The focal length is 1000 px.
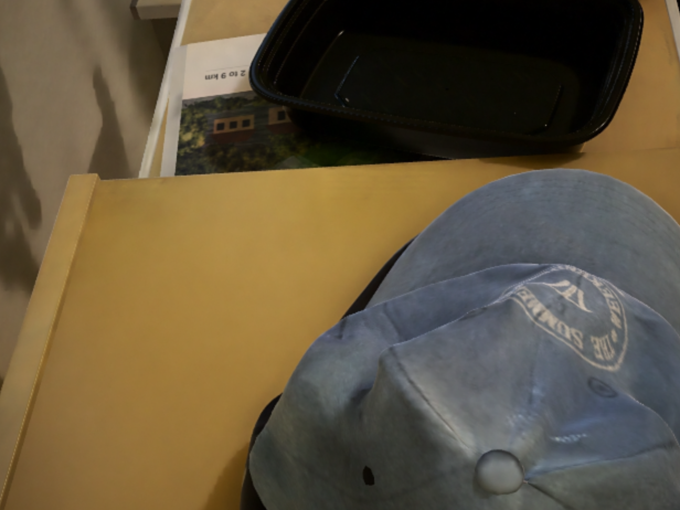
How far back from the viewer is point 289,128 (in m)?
0.632

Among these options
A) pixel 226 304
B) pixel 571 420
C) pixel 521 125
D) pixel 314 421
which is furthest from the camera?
pixel 521 125

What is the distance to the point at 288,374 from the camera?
1.555ft

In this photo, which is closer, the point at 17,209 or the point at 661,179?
the point at 661,179

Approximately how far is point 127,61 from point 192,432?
524 mm

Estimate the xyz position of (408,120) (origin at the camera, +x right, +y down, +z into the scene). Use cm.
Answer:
(3.9, -7.5, 55.7)

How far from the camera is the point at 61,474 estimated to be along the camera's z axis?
1.497ft

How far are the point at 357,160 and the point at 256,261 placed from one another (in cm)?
11.5

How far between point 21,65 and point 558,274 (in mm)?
473

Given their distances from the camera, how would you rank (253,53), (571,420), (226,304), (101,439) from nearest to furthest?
(571,420)
(101,439)
(226,304)
(253,53)

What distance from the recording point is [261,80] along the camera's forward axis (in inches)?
23.65

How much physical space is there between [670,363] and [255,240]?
0.788 ft

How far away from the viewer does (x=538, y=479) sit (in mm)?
296

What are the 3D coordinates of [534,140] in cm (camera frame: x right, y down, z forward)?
(10.5, -6.1, 53.4)

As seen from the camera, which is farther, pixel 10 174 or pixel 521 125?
pixel 10 174

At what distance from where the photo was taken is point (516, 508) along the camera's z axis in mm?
292

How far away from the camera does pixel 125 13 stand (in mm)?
896

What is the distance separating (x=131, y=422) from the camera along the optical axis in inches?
18.46

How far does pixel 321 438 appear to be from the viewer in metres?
0.349

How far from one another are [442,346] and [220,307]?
199 millimetres

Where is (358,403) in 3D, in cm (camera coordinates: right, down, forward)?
(0.6, 5.1, 34.4)

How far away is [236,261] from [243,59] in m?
0.211

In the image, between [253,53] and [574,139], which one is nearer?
[574,139]
